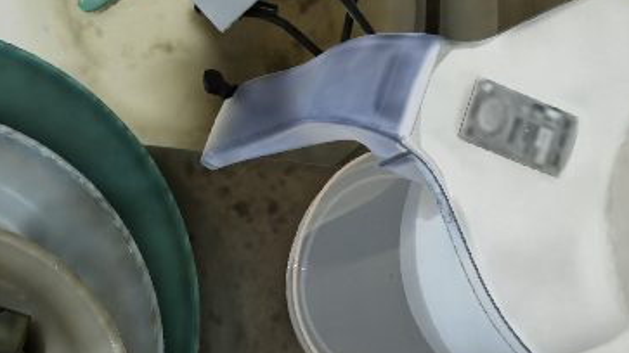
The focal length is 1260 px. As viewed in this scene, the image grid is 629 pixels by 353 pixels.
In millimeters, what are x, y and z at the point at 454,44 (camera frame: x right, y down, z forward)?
(44, -41, 390)

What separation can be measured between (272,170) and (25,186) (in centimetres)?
12.4

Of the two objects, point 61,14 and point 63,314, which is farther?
point 61,14

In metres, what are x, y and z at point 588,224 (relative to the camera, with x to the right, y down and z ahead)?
(0.084, 0.015, 0.381)

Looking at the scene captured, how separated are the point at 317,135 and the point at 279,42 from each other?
1.277 feet

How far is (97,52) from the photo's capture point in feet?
2.513

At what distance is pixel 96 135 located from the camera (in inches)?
23.35

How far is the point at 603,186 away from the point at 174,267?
26.2 centimetres

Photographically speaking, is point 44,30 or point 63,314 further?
point 44,30

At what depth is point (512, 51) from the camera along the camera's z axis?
1.291 ft

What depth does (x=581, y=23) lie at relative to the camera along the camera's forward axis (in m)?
0.401

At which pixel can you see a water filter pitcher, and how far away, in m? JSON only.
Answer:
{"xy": [378, 282], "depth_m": 0.482}

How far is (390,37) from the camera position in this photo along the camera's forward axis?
397 mm

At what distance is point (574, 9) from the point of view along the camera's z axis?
0.402 m

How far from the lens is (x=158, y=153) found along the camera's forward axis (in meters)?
0.614

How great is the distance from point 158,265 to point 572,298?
0.867 feet

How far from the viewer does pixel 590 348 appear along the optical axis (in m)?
0.373
